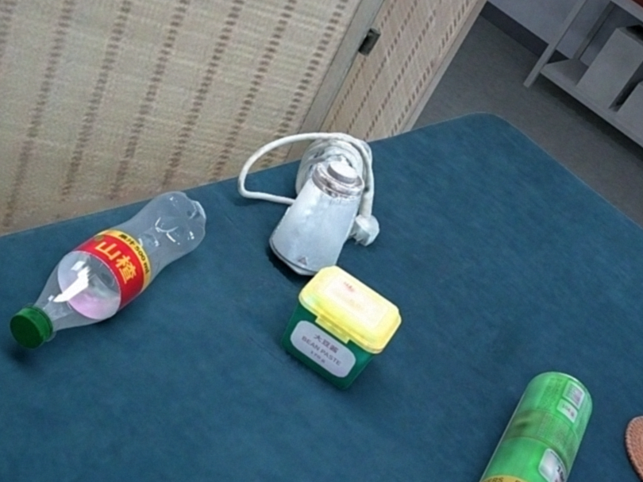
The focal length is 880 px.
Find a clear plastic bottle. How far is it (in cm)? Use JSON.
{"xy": [75, 293], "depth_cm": 68.6}
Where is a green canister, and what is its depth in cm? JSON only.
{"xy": [518, 475], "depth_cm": 72.1}
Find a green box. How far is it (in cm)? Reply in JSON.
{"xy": [325, 362], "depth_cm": 79.8}
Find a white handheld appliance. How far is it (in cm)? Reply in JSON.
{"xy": [309, 247], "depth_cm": 88.3}
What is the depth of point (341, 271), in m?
0.816
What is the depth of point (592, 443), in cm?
90.3
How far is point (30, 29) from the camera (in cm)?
105.6
